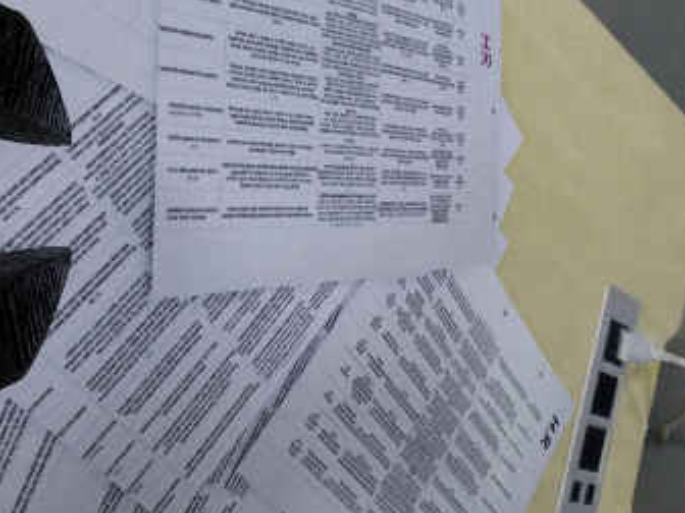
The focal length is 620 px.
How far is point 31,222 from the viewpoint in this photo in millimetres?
229

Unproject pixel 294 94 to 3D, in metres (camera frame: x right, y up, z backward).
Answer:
(-0.024, 0.080, -0.299)

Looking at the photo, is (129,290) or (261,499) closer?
(129,290)

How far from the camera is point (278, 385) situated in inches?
12.75

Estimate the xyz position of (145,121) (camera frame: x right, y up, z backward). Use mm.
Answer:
(-84, 58, -254)

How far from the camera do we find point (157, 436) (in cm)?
27.7

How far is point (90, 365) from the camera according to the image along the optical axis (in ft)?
0.83

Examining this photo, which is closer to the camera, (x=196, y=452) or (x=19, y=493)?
(x=19, y=493)

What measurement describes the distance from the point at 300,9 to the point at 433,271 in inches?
7.15

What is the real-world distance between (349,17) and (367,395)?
21.2 centimetres

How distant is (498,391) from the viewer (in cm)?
46.8

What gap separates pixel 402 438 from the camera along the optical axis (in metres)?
0.40

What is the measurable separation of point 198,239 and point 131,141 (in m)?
0.05

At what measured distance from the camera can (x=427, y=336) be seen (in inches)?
15.81

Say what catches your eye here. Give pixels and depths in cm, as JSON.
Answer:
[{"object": "silver power outlet strip", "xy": [592, 459], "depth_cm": 57.0}]

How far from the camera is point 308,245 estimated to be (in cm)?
31.7

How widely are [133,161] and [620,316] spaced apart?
1.562ft

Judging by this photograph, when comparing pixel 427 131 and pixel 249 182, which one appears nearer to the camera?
pixel 249 182
